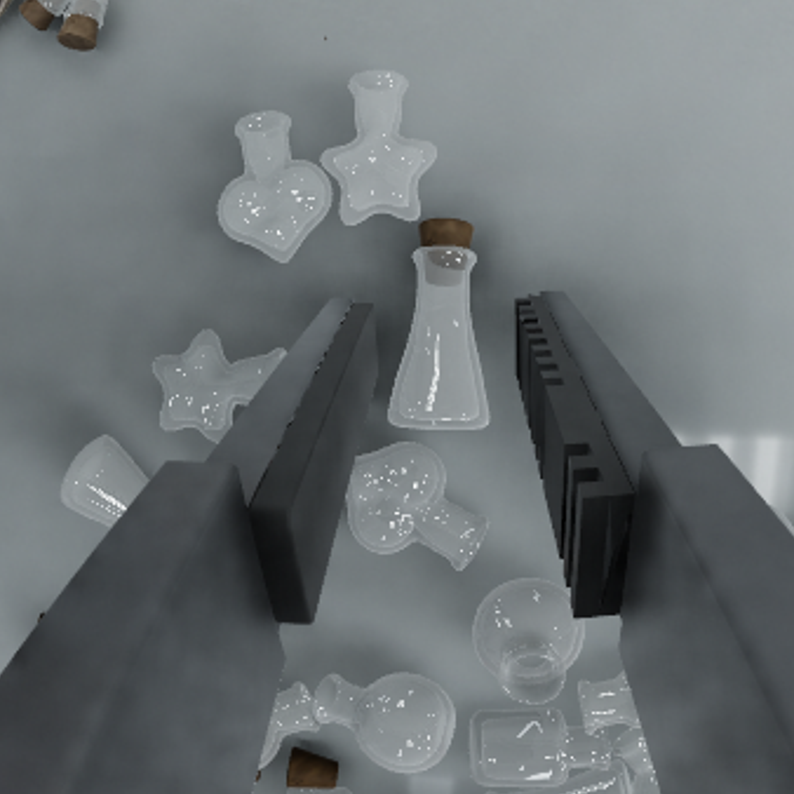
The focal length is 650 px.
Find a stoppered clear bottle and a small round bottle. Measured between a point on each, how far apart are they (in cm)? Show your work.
Stoppered clear bottle: pixel (442, 304), depth ~ 9.9 cm
Small round bottle: pixel (548, 640), depth ~ 8.8 cm
Gap in the image plane ~ 5.3 cm
Depth gap = 9.9 - 8.8 = 1.1 cm
Straight-line distance = sqrt(gap in the image plane**2 + depth gap**2) = sqrt(5.3**2 + 1.1**2) = 5.4 cm
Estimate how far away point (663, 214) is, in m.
0.11
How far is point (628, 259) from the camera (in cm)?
10.8
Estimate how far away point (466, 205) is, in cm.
11.0
